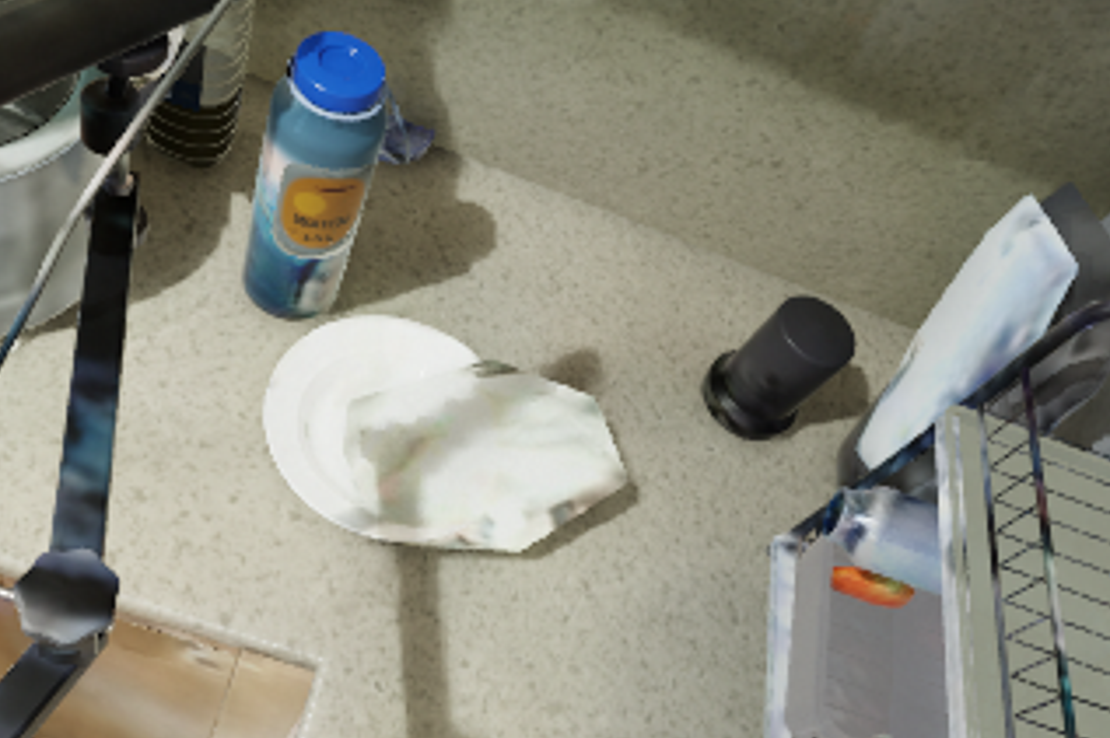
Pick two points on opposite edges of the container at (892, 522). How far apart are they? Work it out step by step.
Real size ~ 6.7 cm
Opposite edges: (876, 572), (902, 493)
Apparent size = sqrt((902 - 876)**2 + (572 - 493)**2) = 83 px
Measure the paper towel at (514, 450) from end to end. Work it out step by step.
Real size ~ 23.4 cm
Opposite edges: (364, 495), (605, 424)
Apparent size = sqrt((605 - 364)**2 + (495 - 424)**2) = 251 px
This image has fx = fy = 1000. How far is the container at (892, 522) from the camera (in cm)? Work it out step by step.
Distance from the camera = focal length * real size / apparent size = 1000 * 6.7 / 83 = 80.7 cm
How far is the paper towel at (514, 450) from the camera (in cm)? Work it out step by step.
Distance from the camera = focal length * real size / apparent size = 1000 * 23.4 / 251 = 93.2 cm
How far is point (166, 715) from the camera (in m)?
1.179
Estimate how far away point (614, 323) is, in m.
1.075
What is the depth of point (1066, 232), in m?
0.824
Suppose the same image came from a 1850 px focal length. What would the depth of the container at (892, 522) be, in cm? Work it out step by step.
Distance from the camera = focal length * real size / apparent size = 1850 * 6.7 / 83 = 149.3 cm
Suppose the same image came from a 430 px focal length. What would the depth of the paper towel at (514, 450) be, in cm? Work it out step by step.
Distance from the camera = focal length * real size / apparent size = 430 * 23.4 / 251 = 40.1 cm
